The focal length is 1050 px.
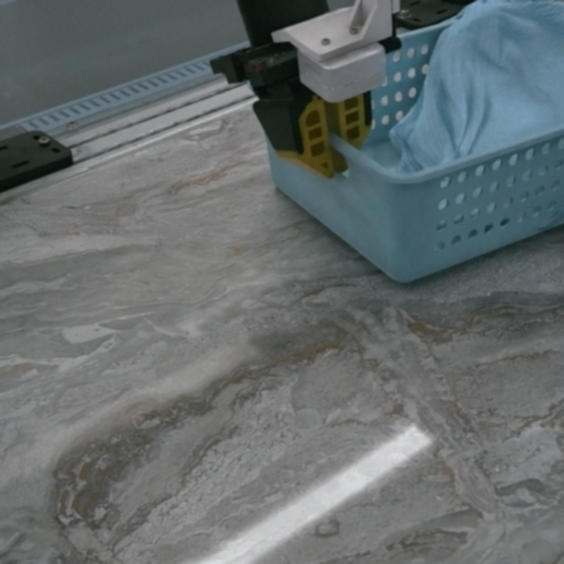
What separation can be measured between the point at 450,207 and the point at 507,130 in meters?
0.127

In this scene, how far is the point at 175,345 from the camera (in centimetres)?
67.5

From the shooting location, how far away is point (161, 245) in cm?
77.8

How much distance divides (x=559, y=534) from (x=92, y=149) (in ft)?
1.823

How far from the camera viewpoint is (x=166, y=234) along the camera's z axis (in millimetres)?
791

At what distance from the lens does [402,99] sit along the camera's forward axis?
875mm

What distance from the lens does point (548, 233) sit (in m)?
0.761

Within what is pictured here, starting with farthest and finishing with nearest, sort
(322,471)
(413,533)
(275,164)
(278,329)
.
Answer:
(275,164) → (278,329) → (322,471) → (413,533)

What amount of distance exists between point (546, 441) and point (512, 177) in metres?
0.247

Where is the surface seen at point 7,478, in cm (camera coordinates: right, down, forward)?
(-15.2, 10.8, 58.2)

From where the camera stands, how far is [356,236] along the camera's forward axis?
2.420 ft

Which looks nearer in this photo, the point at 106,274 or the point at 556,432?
the point at 556,432

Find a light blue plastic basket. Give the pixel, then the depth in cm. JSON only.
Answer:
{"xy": [374, 213], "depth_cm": 70.0}

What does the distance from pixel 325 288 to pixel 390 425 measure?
14.5cm

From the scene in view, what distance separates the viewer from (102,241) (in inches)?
31.00

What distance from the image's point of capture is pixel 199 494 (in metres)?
0.562

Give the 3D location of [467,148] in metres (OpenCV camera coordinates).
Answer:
(0.138, -0.099, 0.784)

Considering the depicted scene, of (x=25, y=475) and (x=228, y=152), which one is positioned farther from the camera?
(x=228, y=152)
